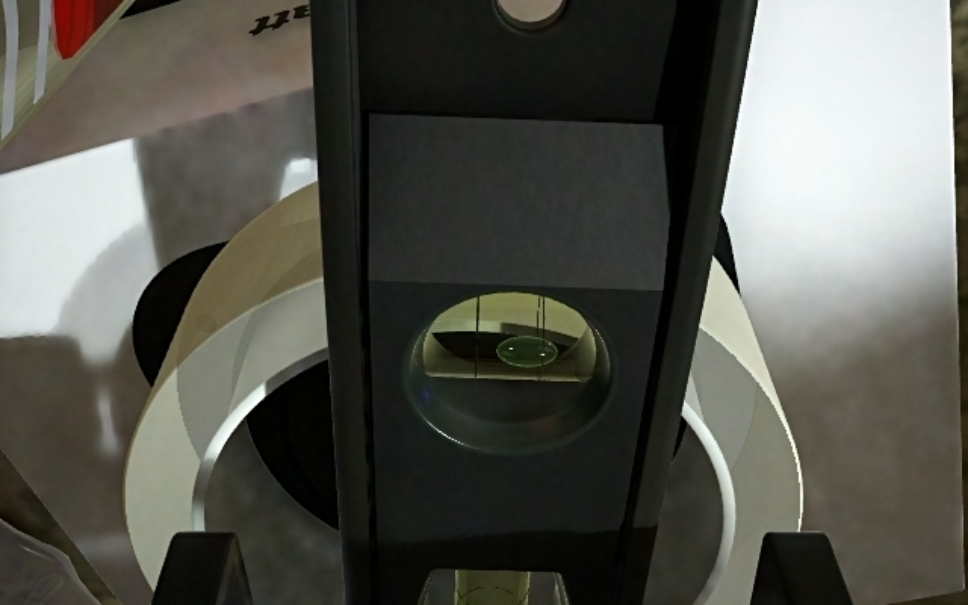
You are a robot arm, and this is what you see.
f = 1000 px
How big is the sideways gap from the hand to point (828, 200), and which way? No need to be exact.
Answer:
Right by 5 centimetres
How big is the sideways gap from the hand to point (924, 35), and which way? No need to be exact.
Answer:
Right by 6 centimetres
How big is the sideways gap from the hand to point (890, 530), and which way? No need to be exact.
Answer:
Right by 7 centimetres
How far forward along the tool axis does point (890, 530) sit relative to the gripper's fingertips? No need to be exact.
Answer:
Around 4 centimetres
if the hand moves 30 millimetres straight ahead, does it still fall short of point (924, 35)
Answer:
Yes
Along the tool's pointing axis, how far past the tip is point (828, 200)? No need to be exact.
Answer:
Around 4 centimetres
